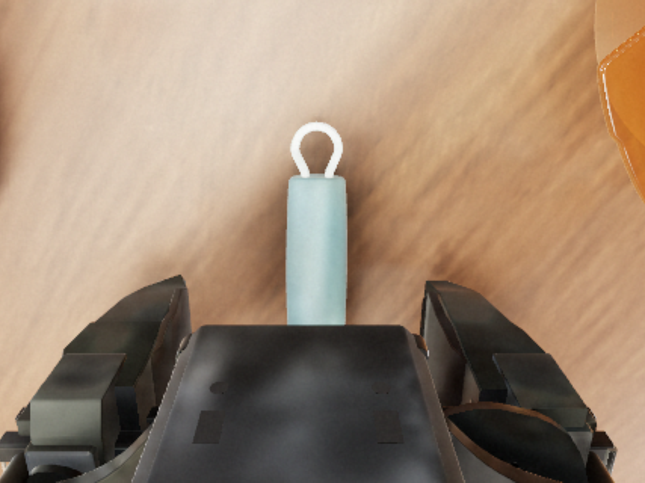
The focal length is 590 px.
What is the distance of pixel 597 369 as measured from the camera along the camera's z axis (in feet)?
0.512

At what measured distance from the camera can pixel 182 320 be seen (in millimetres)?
123

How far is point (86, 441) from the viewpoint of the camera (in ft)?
0.289

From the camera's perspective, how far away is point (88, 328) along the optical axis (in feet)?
0.355

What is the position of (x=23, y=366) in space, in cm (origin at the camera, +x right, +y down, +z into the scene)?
(-8.2, 3.4, 15.9)

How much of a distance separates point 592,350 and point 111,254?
0.126 metres

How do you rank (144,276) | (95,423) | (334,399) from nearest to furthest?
(334,399) < (95,423) < (144,276)

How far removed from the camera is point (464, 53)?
12.7 centimetres

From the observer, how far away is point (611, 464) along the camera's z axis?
95 mm

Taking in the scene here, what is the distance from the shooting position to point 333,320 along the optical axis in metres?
0.134

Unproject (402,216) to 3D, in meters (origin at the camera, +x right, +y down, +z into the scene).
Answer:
(0.019, -0.006, 0.141)

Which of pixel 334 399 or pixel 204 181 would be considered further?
pixel 204 181

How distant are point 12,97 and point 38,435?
3.18 inches

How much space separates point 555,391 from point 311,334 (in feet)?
0.150

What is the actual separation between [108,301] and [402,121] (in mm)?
87

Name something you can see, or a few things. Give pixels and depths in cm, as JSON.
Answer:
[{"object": "white skimmer", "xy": [324, 216], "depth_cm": 12.8}]

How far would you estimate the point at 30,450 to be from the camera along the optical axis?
8.7 centimetres

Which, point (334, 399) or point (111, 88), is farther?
point (111, 88)
